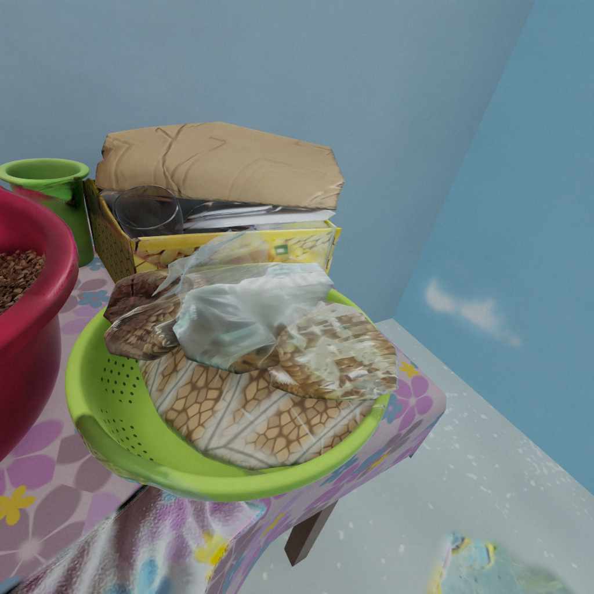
From the viewpoint of this photo, the brown cardboard sheet at (210, 165) is 19 inches away.
The extra depth of point (380, 151) over point (106, 464) is 41 inches.
distance from the brown cardboard sheet at (210, 165) to the clear drinking glass at (166, 218) is roughly 4 inches
Comparing point (465, 79) and the clear drinking glass at (166, 218), the more distant object is point (465, 79).
Measured from the camera, point (202, 473) is 13 inches away.
